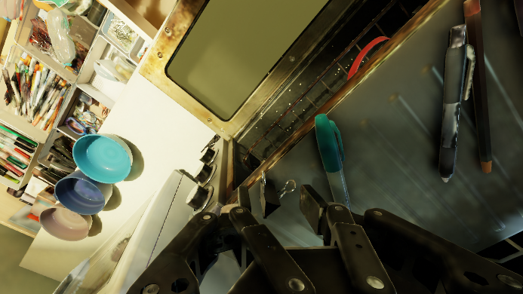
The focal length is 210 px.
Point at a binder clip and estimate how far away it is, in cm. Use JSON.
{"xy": [268, 190], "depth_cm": 20.3}
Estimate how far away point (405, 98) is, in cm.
17.5
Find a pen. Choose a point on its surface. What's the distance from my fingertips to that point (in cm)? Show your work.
Where the fingertips would meet: at (272, 195), depth ≈ 16.8 cm
Pen: at (459, 53), depth ≈ 14.8 cm
Forward = object depth − fingertip depth = 14.8 − 16.8 = -2.0 cm
Right of the fingertips ≈ 13.1 cm
Down from the fingertips ≈ -10.4 cm
Total distance = √(forward² + right² + down²) = √((-2.0)² + 13.1² + (-10.4)²) = 16.8 cm
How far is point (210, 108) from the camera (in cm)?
36.7
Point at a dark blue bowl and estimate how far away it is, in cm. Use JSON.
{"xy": [73, 193], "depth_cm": 51.1}
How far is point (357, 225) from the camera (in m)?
0.096
